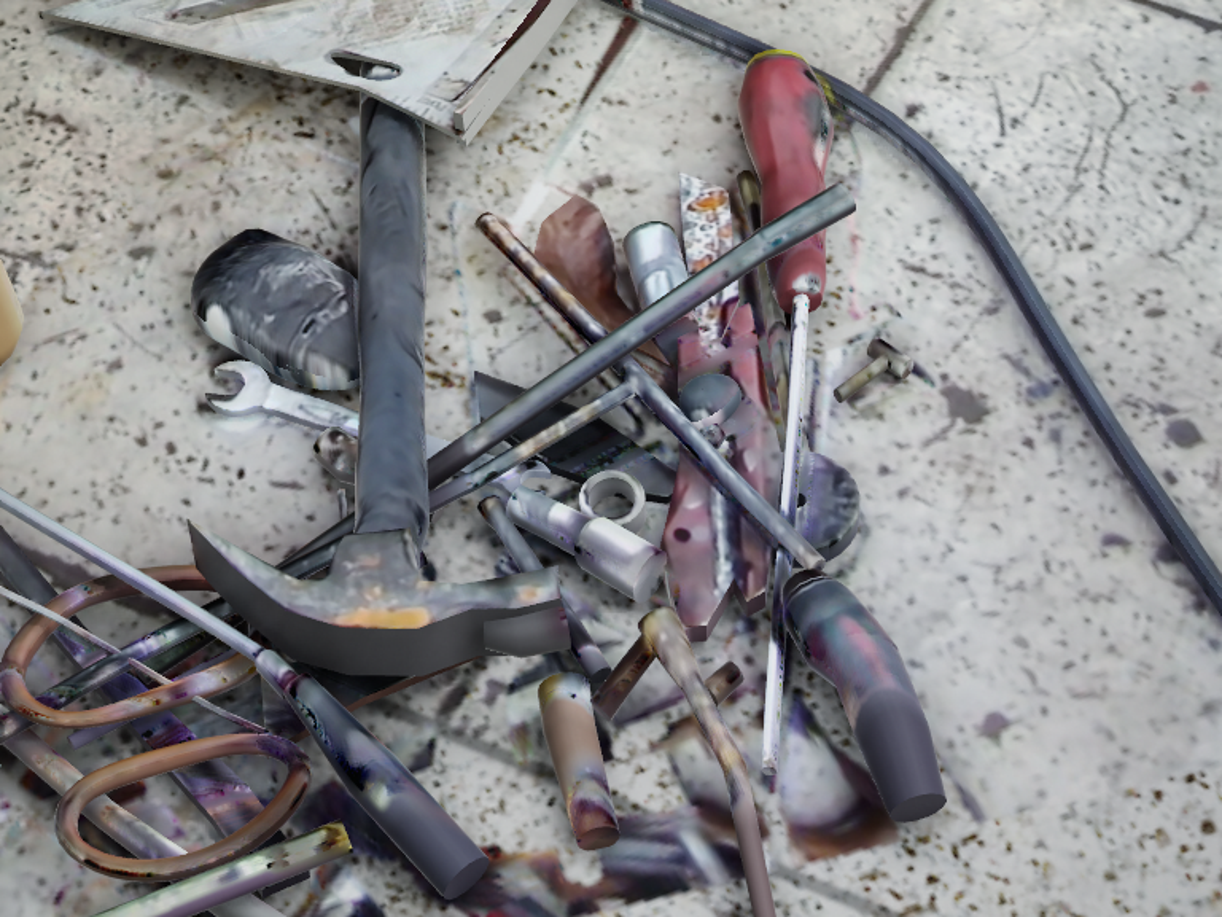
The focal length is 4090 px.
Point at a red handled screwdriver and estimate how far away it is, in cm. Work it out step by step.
Position in the image: (791, 147)
Opposite edges: (744, 142), (832, 124)
Span in pixels = sqrt((832 - 744)**2 + (142 - 124)**2) = 90 px
Physical span ~ 3.2 cm
Depth = focal length * physical span / span in pixels = 4090 * 3.2 / 90 = 145.4 cm
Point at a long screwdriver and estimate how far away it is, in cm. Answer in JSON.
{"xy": [428, 830], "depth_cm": 125.4}
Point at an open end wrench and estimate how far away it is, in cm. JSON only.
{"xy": [341, 416], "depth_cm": 138.8}
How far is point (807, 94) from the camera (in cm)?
144.6
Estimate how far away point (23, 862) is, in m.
1.281
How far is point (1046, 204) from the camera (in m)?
1.443
